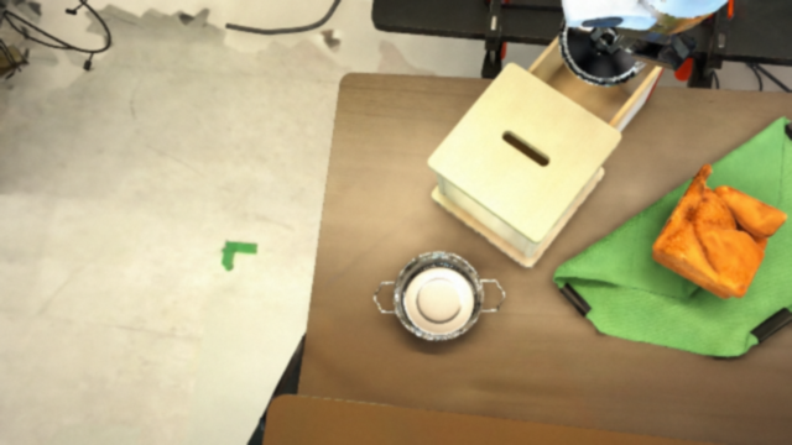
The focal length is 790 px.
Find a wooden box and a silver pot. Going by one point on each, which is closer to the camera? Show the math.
Wooden box: pixel (517, 208), depth ≈ 80.9 cm
Silver pot: pixel (427, 281), depth ≈ 90.9 cm
Depths: 80.9 < 90.9
Answer: wooden box
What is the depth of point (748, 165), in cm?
90.3
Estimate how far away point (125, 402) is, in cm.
162.1
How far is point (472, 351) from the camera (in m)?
0.881
